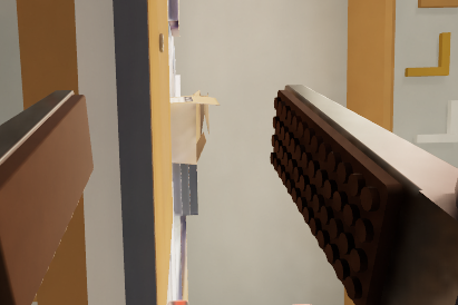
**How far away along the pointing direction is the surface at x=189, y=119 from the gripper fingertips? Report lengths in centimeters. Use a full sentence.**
Ignoring sideways offset, the surface at x=189, y=119 is ahead of the fingertips along the approach axis by 41.1 centimeters.

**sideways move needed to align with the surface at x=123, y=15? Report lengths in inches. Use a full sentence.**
Measured sideways from the fingers, the position of the surface at x=123, y=15 is 0.7 inches to the left.

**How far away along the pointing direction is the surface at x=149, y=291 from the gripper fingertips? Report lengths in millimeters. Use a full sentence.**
Projected onto the approach axis, the distance from the fingertips to the surface at x=149, y=291 comes to 13 millimeters.

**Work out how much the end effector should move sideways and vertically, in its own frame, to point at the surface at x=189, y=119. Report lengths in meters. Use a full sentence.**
The in-plane displacement from the gripper axis to the surface at x=189, y=119 amounts to 0.019 meters to the right and 0.124 meters down.

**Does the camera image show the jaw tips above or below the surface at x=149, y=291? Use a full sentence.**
In the camera image, the jaw tips are above the surface at x=149, y=291.

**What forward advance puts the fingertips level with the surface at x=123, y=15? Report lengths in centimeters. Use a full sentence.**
The surface at x=123, y=15 lies ahead of the gripper tips, along the gripper axis, by 3.8 centimeters.

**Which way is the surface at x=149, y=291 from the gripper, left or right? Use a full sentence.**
Compared with the jaws, the surface at x=149, y=291 is off to the left.

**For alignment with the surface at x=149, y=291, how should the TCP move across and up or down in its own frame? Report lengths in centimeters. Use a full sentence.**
Aligning the claw with the surface at x=149, y=291 in the gripper's own frame takes 1.1 centimeters to the left and 6.5 centimeters down.

